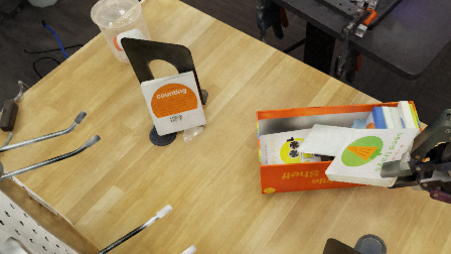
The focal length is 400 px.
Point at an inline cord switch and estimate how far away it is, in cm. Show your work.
Pixel: (8, 108)
Opposite edges: (4, 132), (11, 99)
Size in pixels = √((11 - 4)² + (132 - 99)²) = 34 px
Actual size ≈ 6.4 cm
Distance = focal length × actual size / size in pixels = 400 × 6.4 / 34 = 75.3 cm
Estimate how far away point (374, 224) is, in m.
0.666
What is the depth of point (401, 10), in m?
0.917
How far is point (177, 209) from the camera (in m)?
0.671
